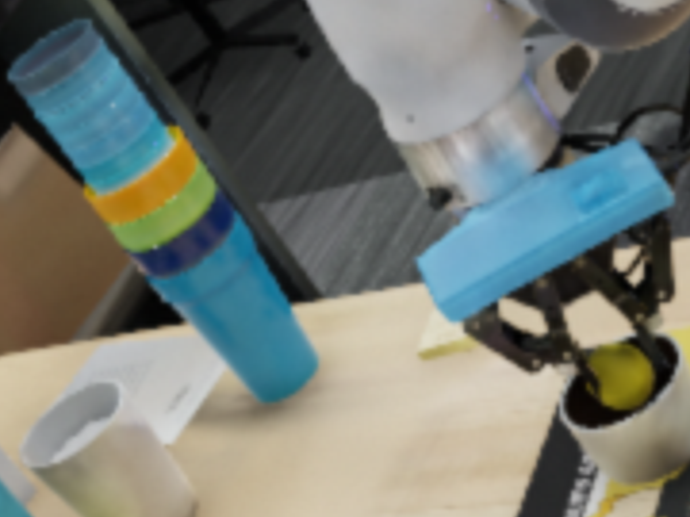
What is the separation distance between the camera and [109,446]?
1229mm

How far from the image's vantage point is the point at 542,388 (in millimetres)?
1186

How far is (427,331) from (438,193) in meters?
0.406

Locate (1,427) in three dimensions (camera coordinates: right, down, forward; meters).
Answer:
(-0.327, 0.161, 1.605)

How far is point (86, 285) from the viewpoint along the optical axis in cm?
230.2

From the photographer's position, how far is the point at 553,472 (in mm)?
1088

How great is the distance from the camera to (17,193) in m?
2.237

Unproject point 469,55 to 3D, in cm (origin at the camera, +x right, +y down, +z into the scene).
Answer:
(6.5, -10.6, 87.7)

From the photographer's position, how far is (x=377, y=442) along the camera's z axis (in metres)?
1.243

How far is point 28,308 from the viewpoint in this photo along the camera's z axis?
7.294ft

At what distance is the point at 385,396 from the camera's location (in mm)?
1287
